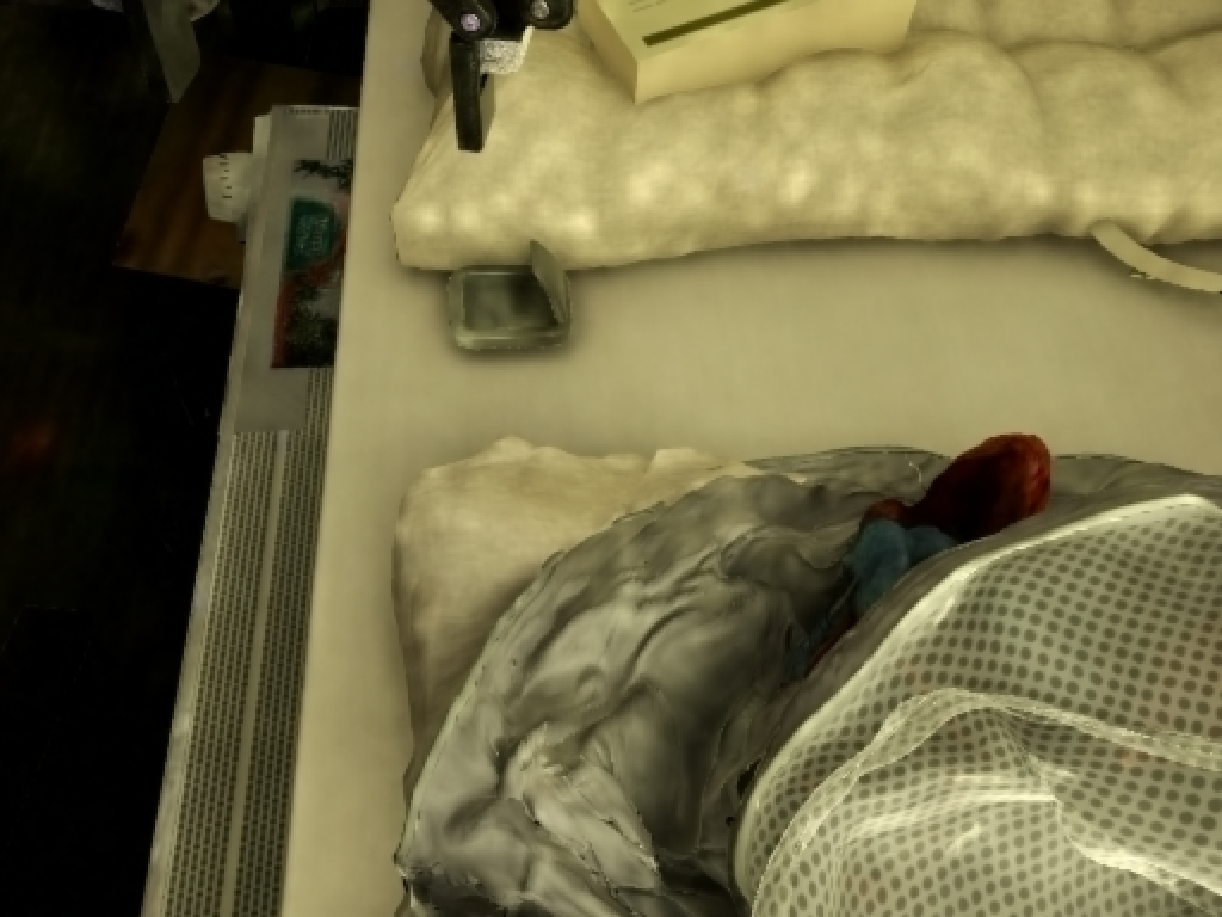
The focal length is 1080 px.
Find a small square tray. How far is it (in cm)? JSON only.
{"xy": [473, 290], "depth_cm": 47.3}
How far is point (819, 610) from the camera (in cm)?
32.1
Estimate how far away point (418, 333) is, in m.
0.463
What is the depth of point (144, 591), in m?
1.201
